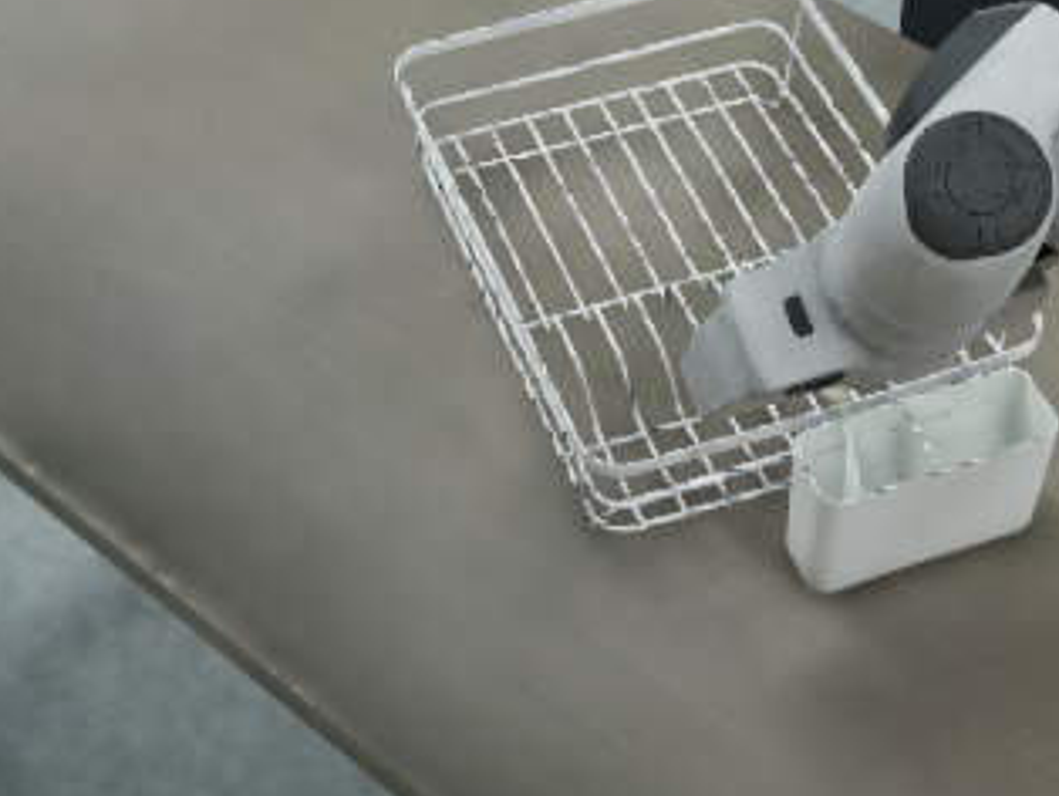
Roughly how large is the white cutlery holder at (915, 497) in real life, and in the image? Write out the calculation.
Physical size ~ 16.1 cm
Edge pixels: (789, 520), (1055, 433)
Apparent size = sqrt((1055 - 789)**2 + (520 - 433)**2) = 280 px
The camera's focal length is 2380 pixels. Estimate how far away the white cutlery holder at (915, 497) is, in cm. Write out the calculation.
Depth = focal length * physical size / apparent size = 2380 * 16.1 / 280 = 136.8 cm
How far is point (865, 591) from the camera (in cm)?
140.1
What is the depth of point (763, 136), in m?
1.70
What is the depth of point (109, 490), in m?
1.46
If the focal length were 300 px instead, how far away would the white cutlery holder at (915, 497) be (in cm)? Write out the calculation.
Depth = focal length * physical size / apparent size = 300 * 16.1 / 280 = 17.2 cm
